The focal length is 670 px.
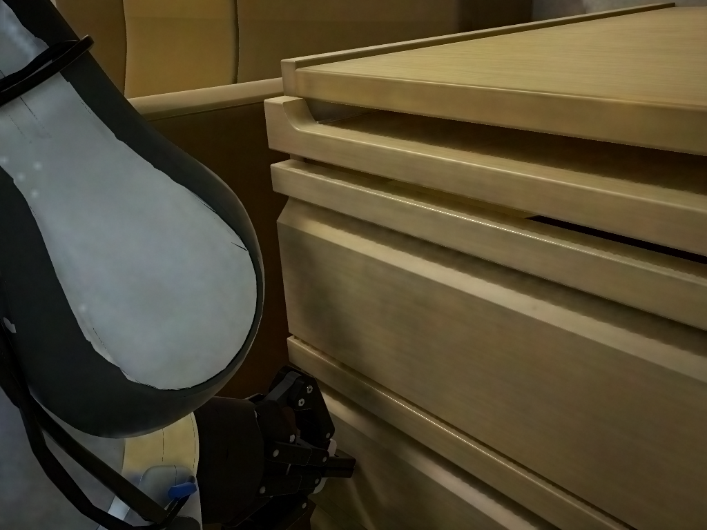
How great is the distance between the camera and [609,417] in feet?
1.042

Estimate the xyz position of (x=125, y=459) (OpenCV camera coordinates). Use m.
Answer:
(-0.105, 0.090, 0.308)

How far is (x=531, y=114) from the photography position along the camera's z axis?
1.055 ft

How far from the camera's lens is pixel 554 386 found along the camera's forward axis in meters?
0.337

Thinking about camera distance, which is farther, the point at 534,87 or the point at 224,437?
the point at 224,437

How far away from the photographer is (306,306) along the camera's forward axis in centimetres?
49.6

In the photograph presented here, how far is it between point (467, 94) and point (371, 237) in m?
0.116

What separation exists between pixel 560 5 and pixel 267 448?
0.736 metres

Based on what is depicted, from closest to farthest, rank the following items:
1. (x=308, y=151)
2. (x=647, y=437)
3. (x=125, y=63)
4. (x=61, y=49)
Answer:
(x=61, y=49)
(x=647, y=437)
(x=308, y=151)
(x=125, y=63)

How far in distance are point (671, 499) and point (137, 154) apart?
0.900 feet

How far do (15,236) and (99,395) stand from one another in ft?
0.184

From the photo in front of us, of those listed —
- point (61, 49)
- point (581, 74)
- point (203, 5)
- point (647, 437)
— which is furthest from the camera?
point (203, 5)

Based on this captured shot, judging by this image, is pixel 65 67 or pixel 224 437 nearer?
pixel 65 67

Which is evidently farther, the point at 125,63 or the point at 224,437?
the point at 125,63

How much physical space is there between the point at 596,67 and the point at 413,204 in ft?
0.418

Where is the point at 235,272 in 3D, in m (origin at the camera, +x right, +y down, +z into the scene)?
(-0.041, 0.003, 0.233)

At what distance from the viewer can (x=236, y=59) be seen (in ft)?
4.223

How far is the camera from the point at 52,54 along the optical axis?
0.193 m

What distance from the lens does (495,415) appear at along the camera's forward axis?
37.7 centimetres

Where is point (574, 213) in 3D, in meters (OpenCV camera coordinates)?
(0.099, -0.023, 0.298)

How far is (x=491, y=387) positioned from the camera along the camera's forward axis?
372 millimetres

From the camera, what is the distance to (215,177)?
24.4cm

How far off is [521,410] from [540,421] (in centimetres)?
1.2
